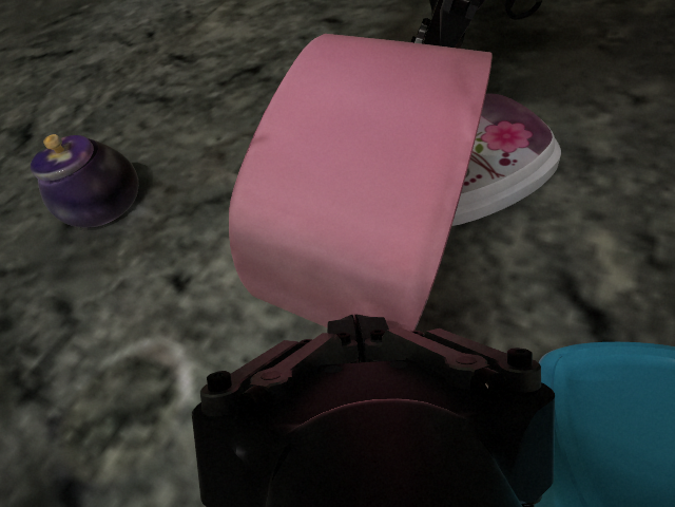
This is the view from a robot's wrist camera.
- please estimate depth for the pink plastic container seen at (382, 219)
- Roughly 19.3 cm.
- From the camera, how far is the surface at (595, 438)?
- I'd say 19.9 cm.
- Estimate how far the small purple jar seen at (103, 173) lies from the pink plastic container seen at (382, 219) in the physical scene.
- Approximately 36.4 cm.
